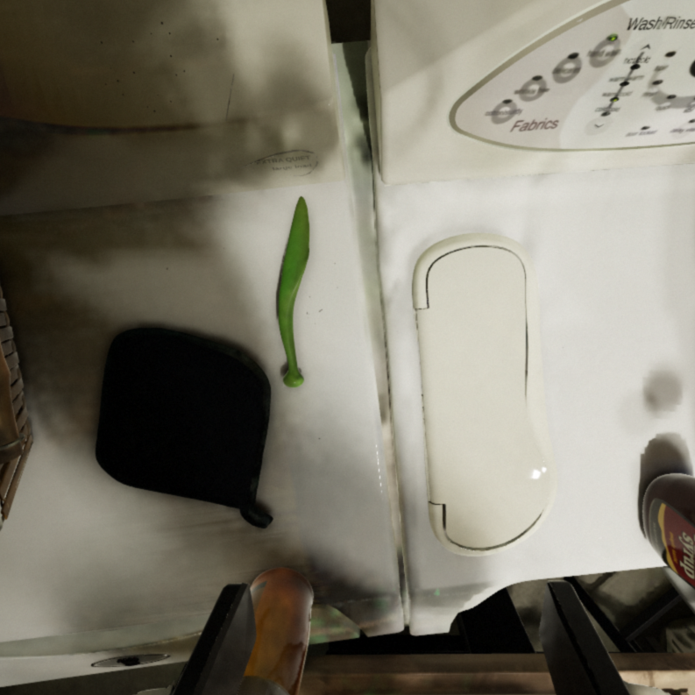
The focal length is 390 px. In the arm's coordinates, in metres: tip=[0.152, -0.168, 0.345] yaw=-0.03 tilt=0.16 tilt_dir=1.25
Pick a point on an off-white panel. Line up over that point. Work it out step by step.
Off-white panel: at (470, 460)
Where the gripper would land: (377, 375)
Gap right in the picture: about 0.092 m
Gap up in the picture: about -0.080 m
Picture right, in the arm's axes = (cos(yaw), sin(yaw)) = (cos(-0.03), sin(-0.03)) = (1.000, -0.030)
Picture up, in the arm's axes = (-sin(yaw), cos(yaw)) = (0.030, 1.000)
Move = gap right * picture right + gap up * picture up = 0.092 * (1.000, -0.030) + (-0.080) * (0.030, 1.000) = (0.090, -0.083) m
New position = tip + move = (0.152, -0.168) + (0.090, -0.083) = (0.242, -0.251) m
Length of the move = sqrt(0.090^2 + (-0.083)^2) = 0.122 m
Lined up before moving (within 0.02 m)? 0.122 >= 0.02, so no
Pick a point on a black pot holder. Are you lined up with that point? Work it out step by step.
Black pot holder: at (171, 400)
Where the gripper would land: (377, 375)
Gap right in the picture: about -0.192 m
Gap up in the picture: about -0.016 m
Picture right, in the arm's axes = (cos(yaw), sin(yaw)) = (cos(-0.03), sin(-0.03)) = (1.000, -0.030)
Picture up, in the arm's axes = (-sin(yaw), cos(yaw)) = (0.030, 1.000)
Move = gap right * picture right + gap up * picture up = -0.192 * (1.000, -0.030) + (-0.016) * (0.030, 1.000) = (-0.192, -0.010) m
New position = tip + move = (0.152, -0.168) + (-0.192, -0.010) = (-0.040, -0.178) m
Length of the move = sqrt((-0.192)^2 + (-0.010)^2) = 0.192 m
Lined up (within 0.02 m)? 0.192 >= 0.02, so no
